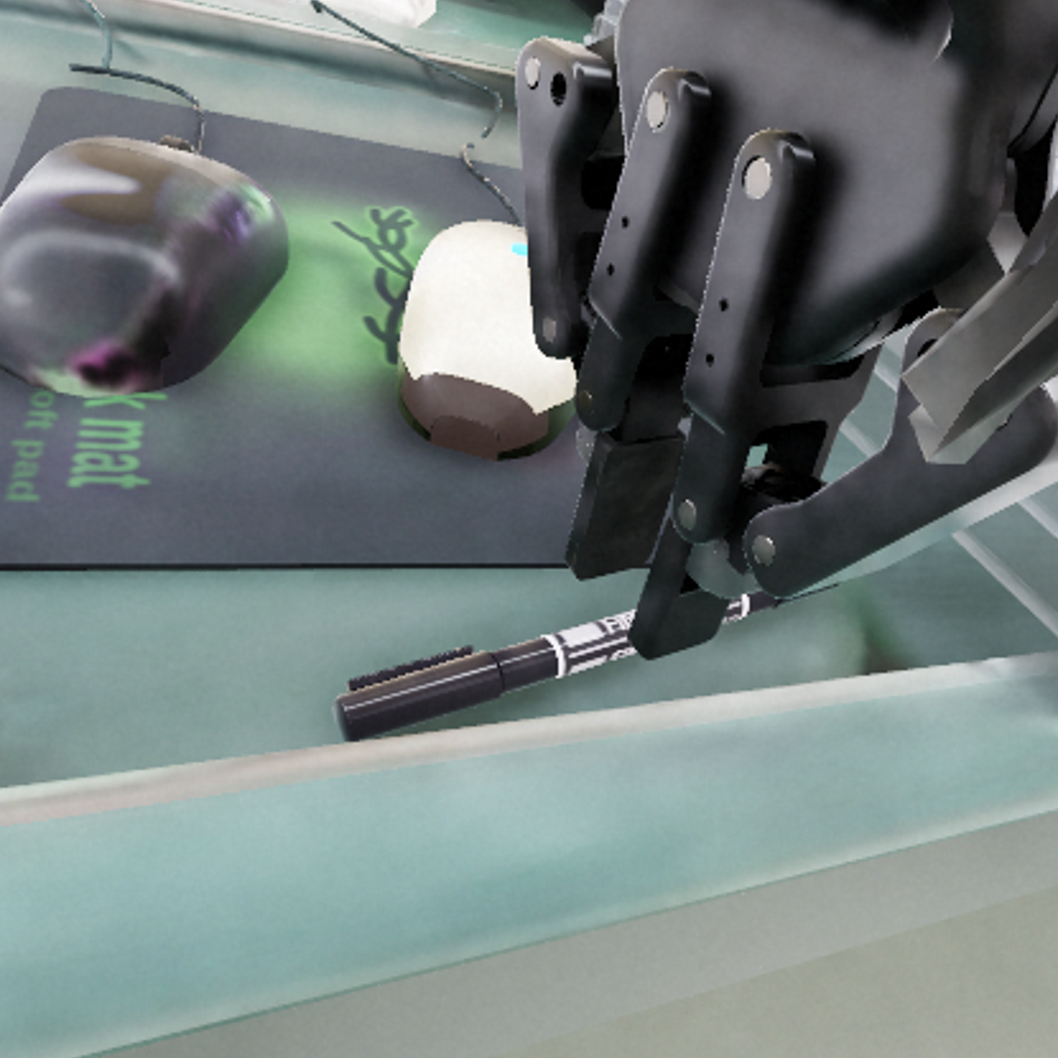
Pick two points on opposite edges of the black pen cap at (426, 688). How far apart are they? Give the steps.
Physical size ≈ 3.3 cm
Endpoints: (334, 716), (497, 667)
Size in pixels = √((497 − 334)² + (716 − 667)²) = 170 px
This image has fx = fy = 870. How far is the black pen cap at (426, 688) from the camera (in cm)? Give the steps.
Depth = focal length × physical size ÷ size in pixels = 870 × 3.3 ÷ 170 = 16.9 cm
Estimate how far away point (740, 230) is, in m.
0.126
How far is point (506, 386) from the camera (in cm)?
23.6
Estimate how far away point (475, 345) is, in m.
0.237
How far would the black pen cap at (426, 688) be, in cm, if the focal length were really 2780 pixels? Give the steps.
Depth = focal length × physical size ÷ size in pixels = 2780 × 3.3 ÷ 170 = 54.0 cm
